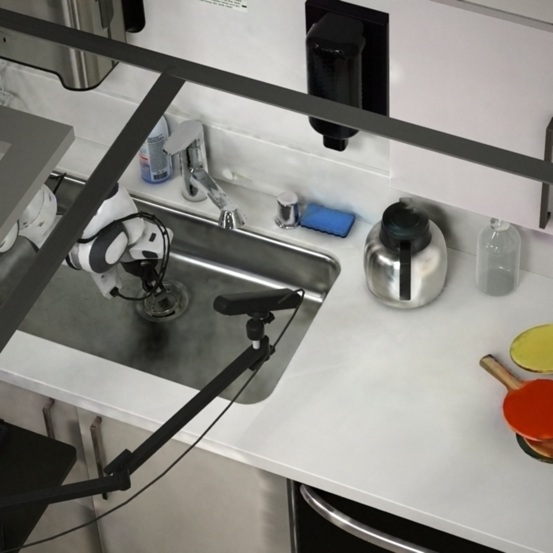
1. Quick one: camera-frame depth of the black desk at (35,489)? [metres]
approx. 3.99 m
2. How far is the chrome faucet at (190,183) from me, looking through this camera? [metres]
approx. 4.43 m
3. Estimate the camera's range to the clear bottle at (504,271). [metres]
approx. 4.20 m
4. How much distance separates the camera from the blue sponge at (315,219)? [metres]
approx. 4.40 m
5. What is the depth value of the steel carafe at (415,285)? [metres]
approx. 4.19 m
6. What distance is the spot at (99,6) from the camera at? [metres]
approx. 4.08 m
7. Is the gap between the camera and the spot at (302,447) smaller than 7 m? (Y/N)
Y
